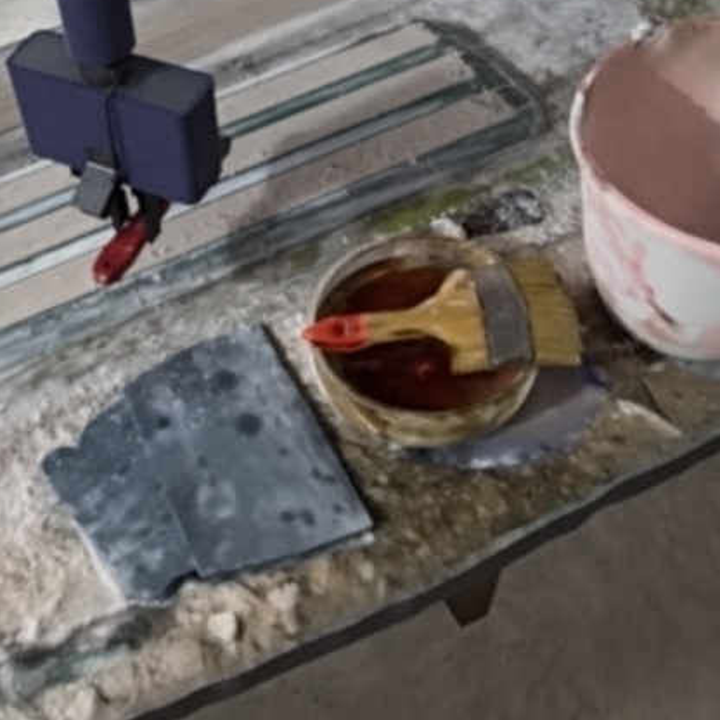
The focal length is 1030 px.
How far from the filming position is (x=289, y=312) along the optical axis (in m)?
0.87

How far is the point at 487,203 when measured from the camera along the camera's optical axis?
0.94 m

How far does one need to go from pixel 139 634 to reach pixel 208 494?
11.5 cm

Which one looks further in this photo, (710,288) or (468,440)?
(468,440)

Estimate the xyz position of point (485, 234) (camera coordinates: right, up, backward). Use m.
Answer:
(0.102, 0.108, -0.914)

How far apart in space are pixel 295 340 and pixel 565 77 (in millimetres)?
404

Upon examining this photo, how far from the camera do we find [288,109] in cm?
98.8

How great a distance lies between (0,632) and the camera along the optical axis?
0.70m

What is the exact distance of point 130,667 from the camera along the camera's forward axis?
688 millimetres

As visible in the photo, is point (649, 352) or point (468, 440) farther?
point (649, 352)

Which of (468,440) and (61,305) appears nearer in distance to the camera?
(468,440)

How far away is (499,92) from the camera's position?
3.285 ft

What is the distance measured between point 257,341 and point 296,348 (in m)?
0.03

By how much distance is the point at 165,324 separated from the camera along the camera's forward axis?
0.86 metres

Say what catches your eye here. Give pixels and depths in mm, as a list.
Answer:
- dark grey slate tile (232,461): 777 mm

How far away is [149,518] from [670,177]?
0.51 m

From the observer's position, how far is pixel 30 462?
2.568 ft

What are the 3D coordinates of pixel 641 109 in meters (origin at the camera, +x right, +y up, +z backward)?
(0.210, 0.193, -0.840)
